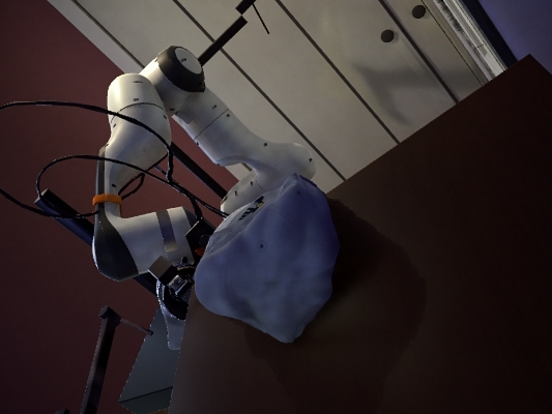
Quick check: how far is the cap located at (x=268, y=291) from the surface at (x=438, y=13)? No need to be exact. Spell it out. One hundred ninety-nine centimetres
Distance from the surface at (x=258, y=84) to the surface at (x=165, y=38)? No need to be exact. Spell it out. Forty-one centimetres
How far off is the cap located at (x=268, y=291) from whoever took this picture? No need to be exact. Spell it out. Forty-three centimetres
closer to camera: the surface at (x=232, y=195) or the surface at (x=258, y=84)? The surface at (x=232, y=195)
Of the two, the surface at (x=98, y=204) and the surface at (x=76, y=108), which one is farther back? The surface at (x=76, y=108)
From the camera, how far is the surface at (x=438, y=13)? No need to be exact. Spell it out. Two hundred fifteen centimetres
How much is the distance from the surface at (x=389, y=186) to the surface at (x=232, y=195)? No need to be exact. Spell it out. Eighty-two centimetres
Does the surface at (x=389, y=186) appear closer to the camera than the surface at (x=165, y=38) in this picture? Yes
